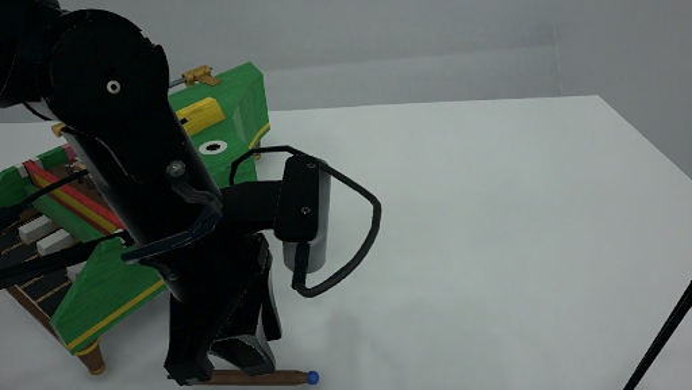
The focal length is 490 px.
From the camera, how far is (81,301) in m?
0.356

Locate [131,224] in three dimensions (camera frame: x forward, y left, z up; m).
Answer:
(0.270, 0.118, -0.016)

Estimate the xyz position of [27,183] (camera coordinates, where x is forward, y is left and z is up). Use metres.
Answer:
(0.461, 0.299, 0.011)

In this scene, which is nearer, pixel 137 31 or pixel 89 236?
pixel 137 31

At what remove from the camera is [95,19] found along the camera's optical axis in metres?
0.225

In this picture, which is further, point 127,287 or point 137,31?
point 127,287

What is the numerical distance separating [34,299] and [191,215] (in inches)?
7.64

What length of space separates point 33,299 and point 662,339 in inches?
16.63

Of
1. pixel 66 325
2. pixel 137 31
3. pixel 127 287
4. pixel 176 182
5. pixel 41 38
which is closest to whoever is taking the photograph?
pixel 41 38

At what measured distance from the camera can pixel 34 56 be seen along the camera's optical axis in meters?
0.207

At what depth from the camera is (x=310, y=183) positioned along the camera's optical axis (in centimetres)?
30.0

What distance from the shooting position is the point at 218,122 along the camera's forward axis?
1.634 feet

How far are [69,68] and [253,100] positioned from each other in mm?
383

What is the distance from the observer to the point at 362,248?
0.249 m

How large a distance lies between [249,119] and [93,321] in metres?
0.292

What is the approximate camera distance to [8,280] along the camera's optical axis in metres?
0.346

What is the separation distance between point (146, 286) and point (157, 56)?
0.225 m

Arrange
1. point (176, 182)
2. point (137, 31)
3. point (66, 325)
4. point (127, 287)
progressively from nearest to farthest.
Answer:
point (137, 31) → point (176, 182) → point (66, 325) → point (127, 287)

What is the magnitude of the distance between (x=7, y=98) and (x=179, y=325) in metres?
0.154

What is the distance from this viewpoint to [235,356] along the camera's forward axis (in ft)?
1.134

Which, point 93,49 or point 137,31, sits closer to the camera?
point 93,49

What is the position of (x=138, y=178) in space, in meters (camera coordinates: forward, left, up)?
(0.248, 0.105, 0.009)

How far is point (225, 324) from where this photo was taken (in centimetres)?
30.2
